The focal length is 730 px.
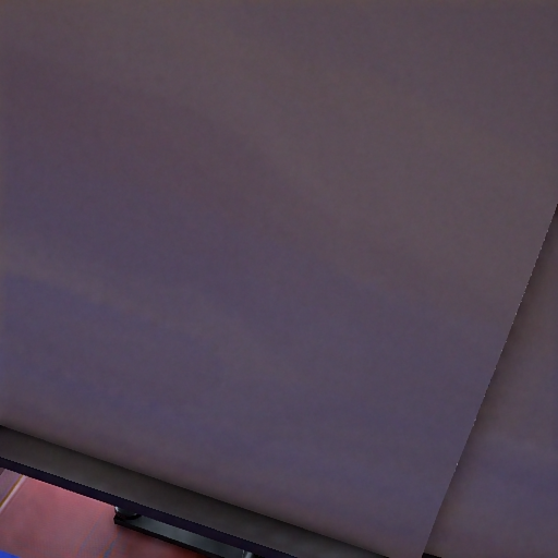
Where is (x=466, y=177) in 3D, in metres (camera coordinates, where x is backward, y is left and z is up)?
(-0.371, -0.096, 0.052)

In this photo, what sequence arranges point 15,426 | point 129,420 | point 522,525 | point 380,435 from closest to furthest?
point 380,435
point 522,525
point 129,420
point 15,426

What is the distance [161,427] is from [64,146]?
0.266 m

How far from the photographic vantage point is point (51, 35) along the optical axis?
1.316 feet

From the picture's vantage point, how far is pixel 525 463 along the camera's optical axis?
0.521 metres

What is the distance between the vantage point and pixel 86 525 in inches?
57.88

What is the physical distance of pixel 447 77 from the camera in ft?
1.123

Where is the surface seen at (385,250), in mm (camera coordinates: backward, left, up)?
(-420, -61, 17)

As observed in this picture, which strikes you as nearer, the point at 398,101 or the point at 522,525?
the point at 398,101

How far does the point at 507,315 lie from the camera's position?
1.369ft

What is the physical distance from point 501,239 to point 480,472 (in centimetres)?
22.8

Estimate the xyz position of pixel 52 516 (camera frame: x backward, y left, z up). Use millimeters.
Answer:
(-1482, 460, -482)

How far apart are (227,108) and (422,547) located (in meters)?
0.403

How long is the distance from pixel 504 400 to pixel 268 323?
16.7 cm

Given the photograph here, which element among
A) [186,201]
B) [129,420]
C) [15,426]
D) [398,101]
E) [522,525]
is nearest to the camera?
[398,101]

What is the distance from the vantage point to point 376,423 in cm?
52.0

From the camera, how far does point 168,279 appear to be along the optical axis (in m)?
0.507

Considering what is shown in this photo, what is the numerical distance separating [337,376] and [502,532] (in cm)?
20.7

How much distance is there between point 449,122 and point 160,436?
0.389m

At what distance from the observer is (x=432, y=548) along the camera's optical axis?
626mm

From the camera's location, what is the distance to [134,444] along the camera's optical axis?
0.648 m

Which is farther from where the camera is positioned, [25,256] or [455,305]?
[25,256]

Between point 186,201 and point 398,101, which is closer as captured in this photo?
point 398,101
